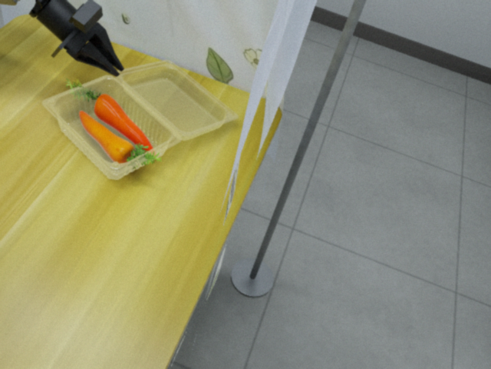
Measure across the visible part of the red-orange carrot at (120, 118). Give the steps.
True size: about 3.4 cm
Endpoints: (112, 127), (126, 113)
Apparent size = sqrt((126 - 112)^2 + (127 - 113)^2) = 20 px
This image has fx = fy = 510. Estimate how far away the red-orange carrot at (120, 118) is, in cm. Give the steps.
Depth = focal length * true size / apparent size = 510 * 3.4 / 20 = 86.7 cm
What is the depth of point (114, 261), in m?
0.75
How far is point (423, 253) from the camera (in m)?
1.83
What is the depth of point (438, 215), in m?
1.97
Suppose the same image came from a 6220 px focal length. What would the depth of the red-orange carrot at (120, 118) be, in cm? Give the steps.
Depth = focal length * true size / apparent size = 6220 * 3.4 / 20 = 1057.4 cm
